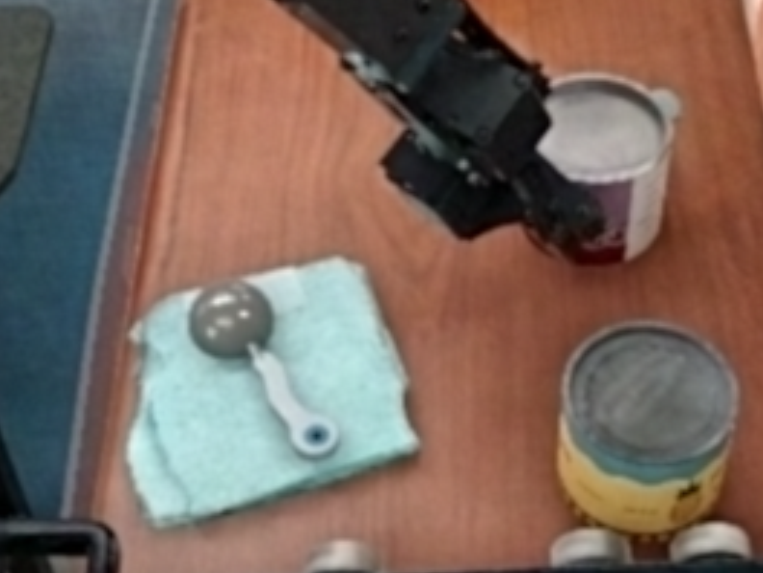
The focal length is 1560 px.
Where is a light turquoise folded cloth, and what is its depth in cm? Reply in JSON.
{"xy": [183, 421], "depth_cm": 61.2}
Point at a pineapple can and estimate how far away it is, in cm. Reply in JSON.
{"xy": [631, 395], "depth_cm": 57.5}
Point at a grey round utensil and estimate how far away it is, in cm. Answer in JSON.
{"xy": [313, 438], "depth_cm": 60.2}
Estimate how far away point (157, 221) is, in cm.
69.6
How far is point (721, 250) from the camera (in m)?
0.693
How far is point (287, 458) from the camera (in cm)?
60.2
